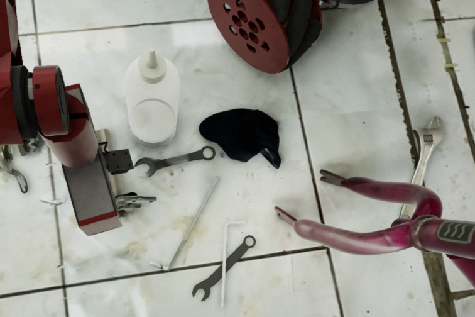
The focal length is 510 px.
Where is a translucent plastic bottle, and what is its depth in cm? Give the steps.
Pixel: (144, 121)
Opposite edges: (126, 102), (178, 102)
Apparent span = 178 - 126 = 52 px
Actual span: about 6.9 cm
Depth = focal length * actual span / apparent span = 510 * 6.9 / 52 = 67.7 cm
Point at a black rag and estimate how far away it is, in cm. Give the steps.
Pixel: (229, 129)
Opposite edges: (199, 125), (279, 141)
Apparent span = sqrt((279 - 199)^2 + (141 - 125)^2) = 82 px
Actual span: about 13.1 cm
Depth = focal length * actual span / apparent span = 510 * 13.1 / 82 = 81.5 cm
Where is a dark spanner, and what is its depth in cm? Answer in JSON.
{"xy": [213, 277], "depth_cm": 77.1}
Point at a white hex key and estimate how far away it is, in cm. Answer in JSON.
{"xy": [225, 250], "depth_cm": 78.0}
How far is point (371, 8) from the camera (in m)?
0.919
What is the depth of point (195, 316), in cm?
76.1
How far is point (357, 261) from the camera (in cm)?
81.0
